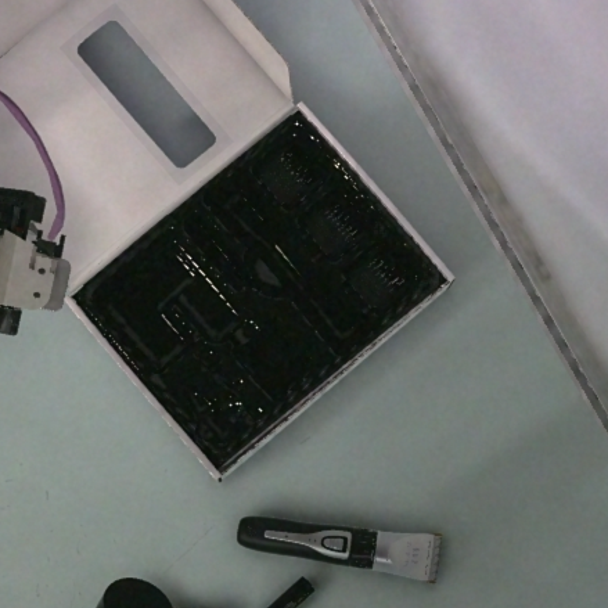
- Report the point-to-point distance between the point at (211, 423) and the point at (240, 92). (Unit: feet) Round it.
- ~1ft
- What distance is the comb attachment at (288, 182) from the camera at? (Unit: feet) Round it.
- ~7ft
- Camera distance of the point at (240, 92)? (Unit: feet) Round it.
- ~7ft
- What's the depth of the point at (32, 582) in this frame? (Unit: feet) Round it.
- ~7ft
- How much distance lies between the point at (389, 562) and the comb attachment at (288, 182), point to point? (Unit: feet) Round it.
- ~1ft
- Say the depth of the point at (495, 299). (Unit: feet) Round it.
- ~7ft
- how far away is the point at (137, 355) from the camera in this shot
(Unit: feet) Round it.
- ~7ft
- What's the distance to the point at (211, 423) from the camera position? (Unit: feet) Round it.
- ~7ft
